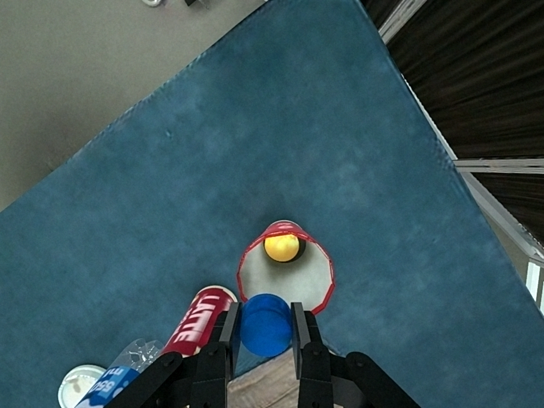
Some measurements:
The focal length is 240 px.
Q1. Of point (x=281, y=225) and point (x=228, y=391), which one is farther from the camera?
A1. Point (x=228, y=391)

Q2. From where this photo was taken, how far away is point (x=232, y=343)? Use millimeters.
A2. Around 119 millimeters

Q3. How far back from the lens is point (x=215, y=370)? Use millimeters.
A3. Around 101 millimeters

